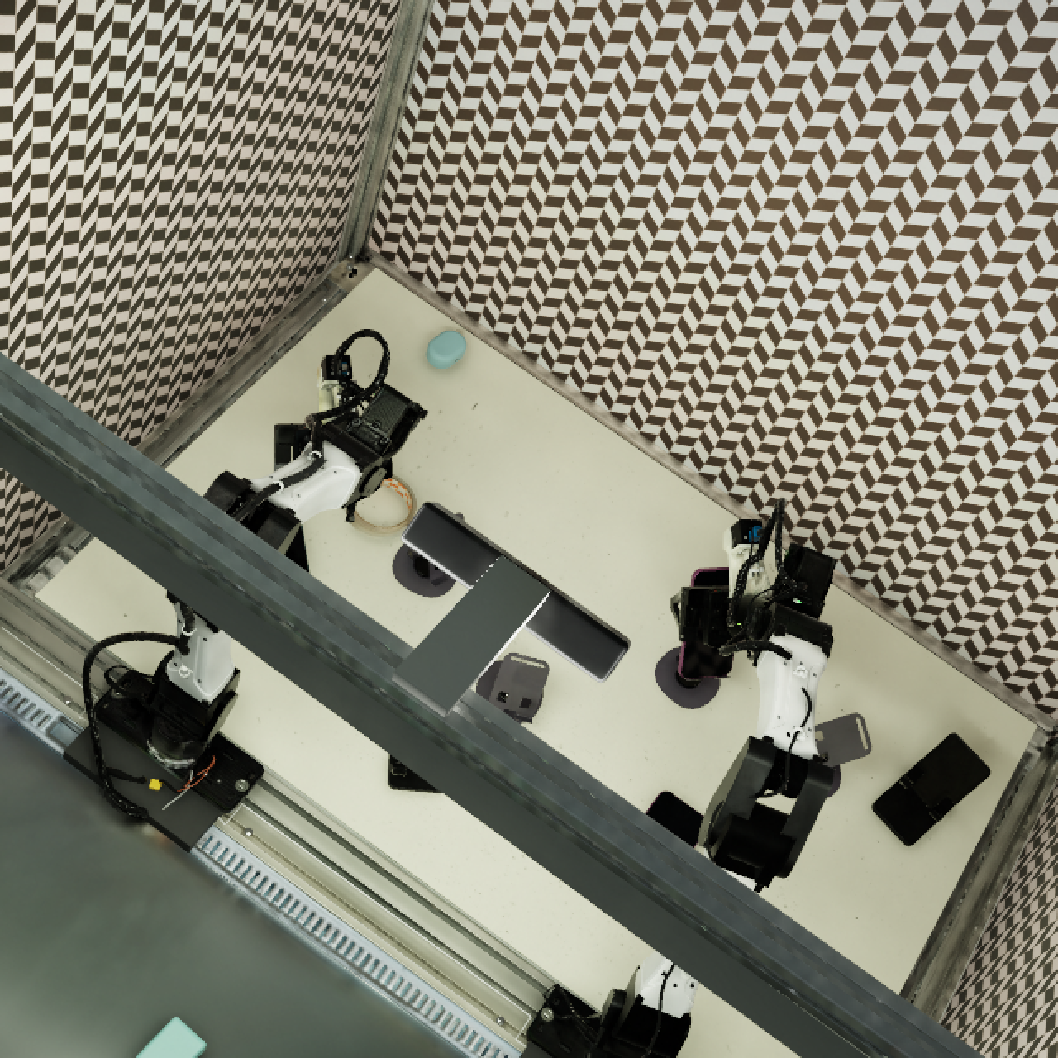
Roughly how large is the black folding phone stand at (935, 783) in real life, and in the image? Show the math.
Actual size ≈ 14.9 cm
Opposite edges: (887, 828), (973, 750)
Apparent size = √((973 - 887)² + (828 - 750)²) = 116 px
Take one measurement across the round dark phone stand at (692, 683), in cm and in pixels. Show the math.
Actual size ≈ 8.3 cm
Opposite edges: (657, 663), (713, 696)
Apparent size = √((713 - 657)² + (696 - 663)²) = 65 px
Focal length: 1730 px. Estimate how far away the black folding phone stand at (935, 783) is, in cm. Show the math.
Depth = focal length × actual size / apparent size = 1730 × 14.9 / 116 = 222.2 cm
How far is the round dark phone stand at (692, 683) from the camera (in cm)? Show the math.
Depth = focal length × actual size / apparent size = 1730 × 8.3 / 65 = 220.9 cm
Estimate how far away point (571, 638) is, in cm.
111.4
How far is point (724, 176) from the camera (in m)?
2.03
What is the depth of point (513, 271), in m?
2.34
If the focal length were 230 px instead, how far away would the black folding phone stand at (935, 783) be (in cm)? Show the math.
Depth = focal length × actual size / apparent size = 230 × 14.9 / 116 = 29.5 cm
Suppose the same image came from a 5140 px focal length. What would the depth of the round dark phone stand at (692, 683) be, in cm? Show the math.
Depth = focal length × actual size / apparent size = 5140 × 8.3 / 65 = 656.3 cm
